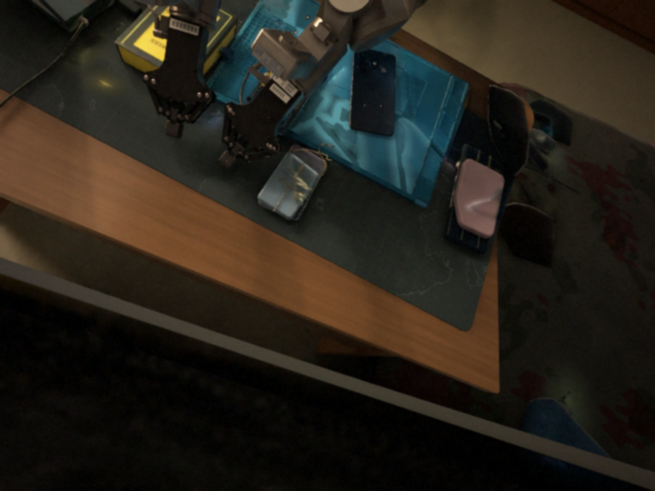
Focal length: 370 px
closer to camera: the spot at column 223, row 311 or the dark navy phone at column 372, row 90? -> The dark navy phone at column 372, row 90
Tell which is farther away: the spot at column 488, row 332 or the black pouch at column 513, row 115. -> The black pouch at column 513, row 115
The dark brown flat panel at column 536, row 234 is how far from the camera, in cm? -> 105.1 cm
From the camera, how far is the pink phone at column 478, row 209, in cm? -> 59.8 cm
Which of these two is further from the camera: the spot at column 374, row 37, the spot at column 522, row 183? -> The spot at column 522, row 183
